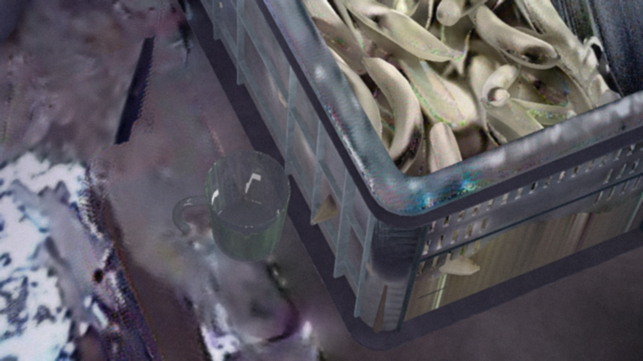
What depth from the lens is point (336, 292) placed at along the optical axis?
4.903ft

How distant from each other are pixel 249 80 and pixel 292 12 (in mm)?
252

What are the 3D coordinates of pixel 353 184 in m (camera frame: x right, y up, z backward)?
(0.028, -0.003, -1.354)

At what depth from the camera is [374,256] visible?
1363 millimetres

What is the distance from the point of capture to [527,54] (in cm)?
150.3

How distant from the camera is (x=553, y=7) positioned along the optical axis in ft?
5.074

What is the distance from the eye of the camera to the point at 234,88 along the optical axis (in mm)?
1605

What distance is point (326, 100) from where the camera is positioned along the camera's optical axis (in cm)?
127.4

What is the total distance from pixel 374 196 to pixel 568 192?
0.241m

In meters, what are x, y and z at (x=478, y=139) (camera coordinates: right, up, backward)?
(0.145, 0.038, -1.468)

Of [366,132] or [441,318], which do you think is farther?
[441,318]

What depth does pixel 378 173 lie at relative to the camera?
1242 millimetres

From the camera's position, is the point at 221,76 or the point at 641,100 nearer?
the point at 641,100

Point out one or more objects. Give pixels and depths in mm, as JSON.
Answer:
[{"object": "clear glass mug", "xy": [249, 231], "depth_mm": 1464}]

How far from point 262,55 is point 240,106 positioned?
0.411ft

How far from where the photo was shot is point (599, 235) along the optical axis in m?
1.522

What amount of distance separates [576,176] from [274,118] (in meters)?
0.318

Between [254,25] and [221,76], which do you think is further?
[221,76]
